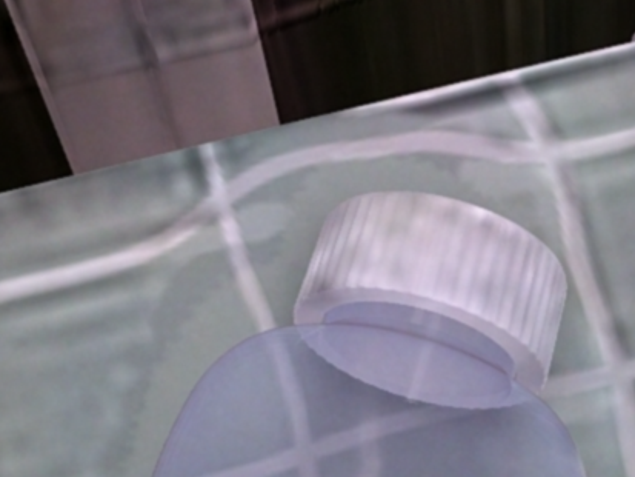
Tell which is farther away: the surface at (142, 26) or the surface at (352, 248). the surface at (142, 26)
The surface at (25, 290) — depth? roughly 34.0 centimeters
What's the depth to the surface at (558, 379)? roughly 32.3 centimeters
